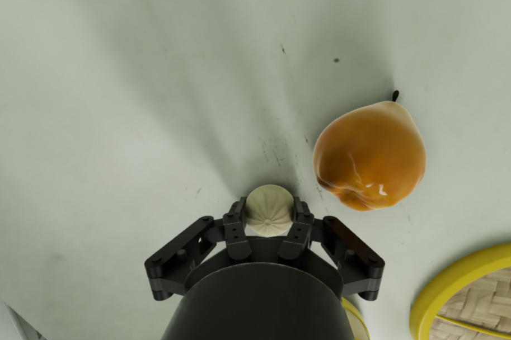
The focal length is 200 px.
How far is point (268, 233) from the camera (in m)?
0.18
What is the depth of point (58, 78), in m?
0.17
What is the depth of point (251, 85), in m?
0.18
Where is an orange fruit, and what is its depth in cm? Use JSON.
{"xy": [383, 170], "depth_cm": 12.4}
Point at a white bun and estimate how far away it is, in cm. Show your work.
Position in the image: (268, 221)
Opposite edges: (269, 184), (269, 236)
Size in pixels = 236 - 184 = 52 px
True size: about 4.8 cm
Depth = focal length * true size / size in pixels = 200 * 4.8 / 52 = 18.5 cm
